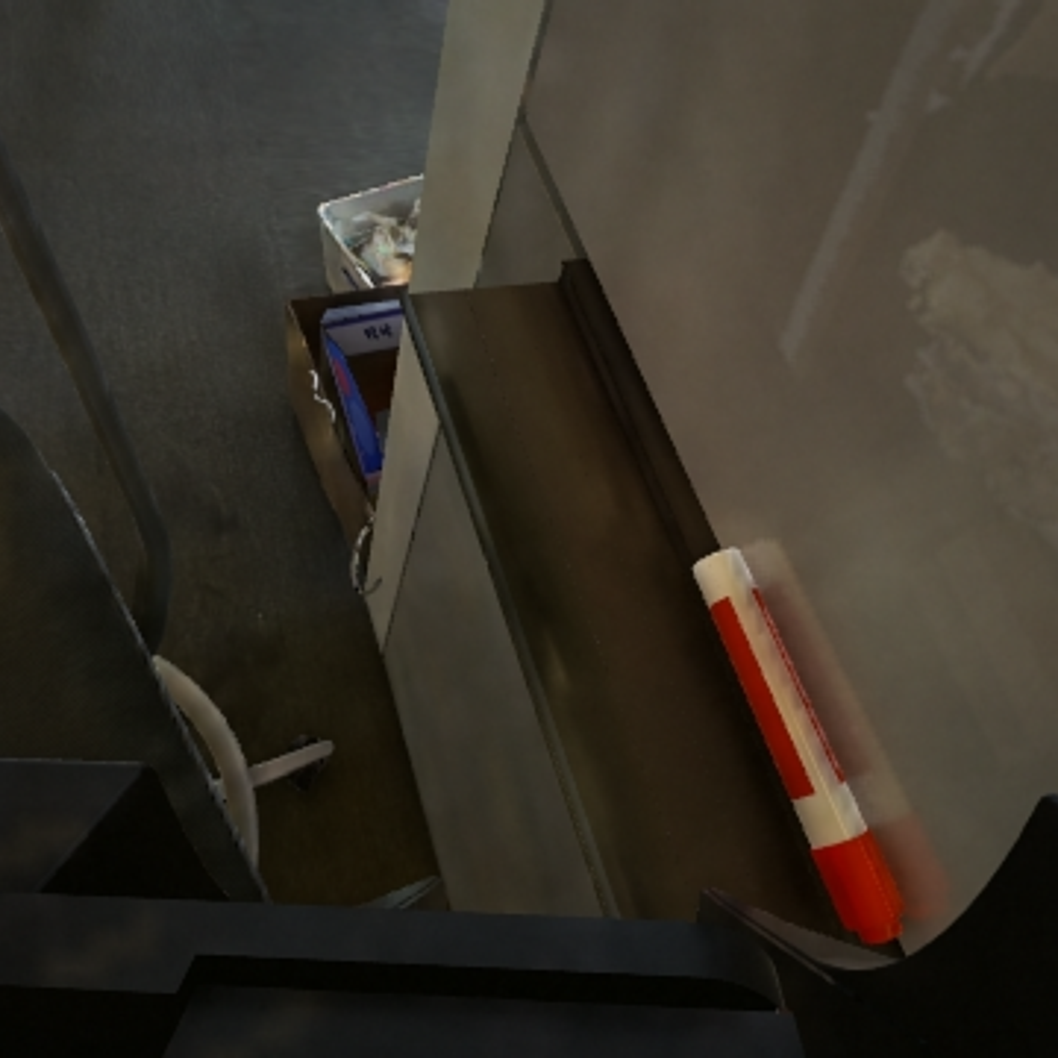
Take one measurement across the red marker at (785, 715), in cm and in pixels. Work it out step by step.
Actual size ~ 9.1 cm
Opposite edges: (714, 552), (840, 840)
Apparent size = sqrt((840 - 714)**2 + (840 - 552)**2) = 314 px
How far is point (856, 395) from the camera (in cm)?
19.2
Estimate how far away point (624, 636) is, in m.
0.254
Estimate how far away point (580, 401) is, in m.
0.292
